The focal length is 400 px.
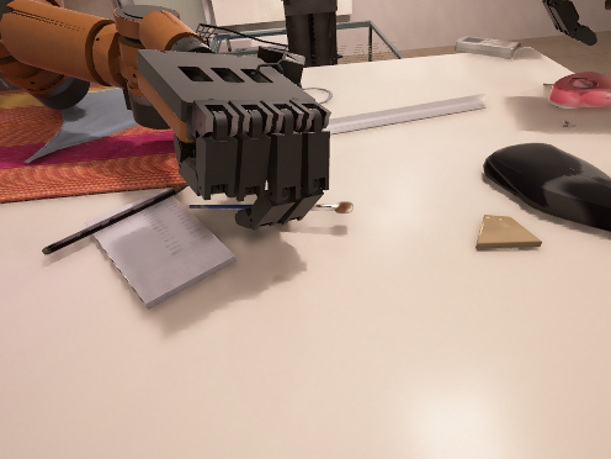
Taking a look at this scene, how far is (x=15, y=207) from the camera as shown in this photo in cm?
54.0

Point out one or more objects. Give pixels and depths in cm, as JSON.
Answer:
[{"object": "white notebook", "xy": [173, 243], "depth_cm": 43.9}, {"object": "grey ruler", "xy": [473, 104], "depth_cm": 65.1}, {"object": "tan trapezoid block", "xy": [500, 237], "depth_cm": 40.0}]

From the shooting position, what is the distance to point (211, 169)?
1.004 ft

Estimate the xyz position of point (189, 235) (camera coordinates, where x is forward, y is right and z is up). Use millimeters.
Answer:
(448, -130, -6)

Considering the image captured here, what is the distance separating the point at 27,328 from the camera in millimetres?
376

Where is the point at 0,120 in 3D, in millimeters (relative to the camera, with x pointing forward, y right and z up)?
(770, -574, 205)

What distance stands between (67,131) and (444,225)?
24.79 inches

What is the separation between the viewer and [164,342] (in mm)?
349

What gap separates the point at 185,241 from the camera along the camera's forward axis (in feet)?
1.45

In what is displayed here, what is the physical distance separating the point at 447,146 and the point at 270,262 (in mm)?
327

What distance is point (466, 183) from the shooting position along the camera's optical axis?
0.49 metres

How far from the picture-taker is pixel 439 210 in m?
0.46

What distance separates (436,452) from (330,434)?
0.07 m

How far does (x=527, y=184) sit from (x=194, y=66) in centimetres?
37.0

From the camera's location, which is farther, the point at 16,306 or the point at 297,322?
the point at 16,306

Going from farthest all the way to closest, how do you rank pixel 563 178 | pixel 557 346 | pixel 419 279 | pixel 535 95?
pixel 535 95 > pixel 563 178 > pixel 419 279 > pixel 557 346

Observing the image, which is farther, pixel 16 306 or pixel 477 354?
pixel 16 306

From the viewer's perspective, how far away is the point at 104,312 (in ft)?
1.25
